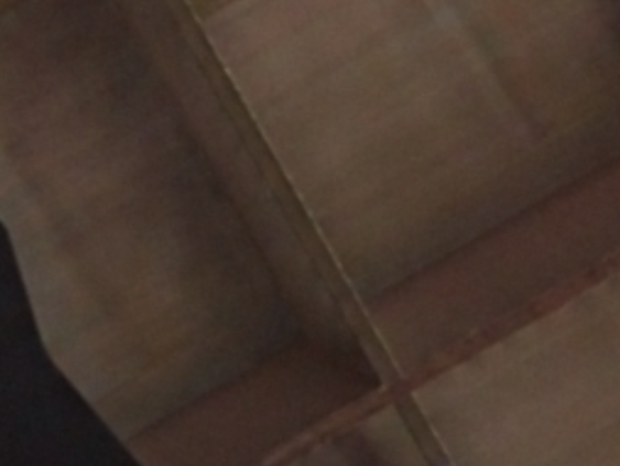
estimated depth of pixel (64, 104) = 21.8 cm
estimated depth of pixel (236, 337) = 22.2 cm
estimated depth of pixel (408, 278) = 22.3 cm
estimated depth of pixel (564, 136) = 22.8 cm
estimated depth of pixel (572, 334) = 22.9 cm
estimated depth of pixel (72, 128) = 21.8 cm
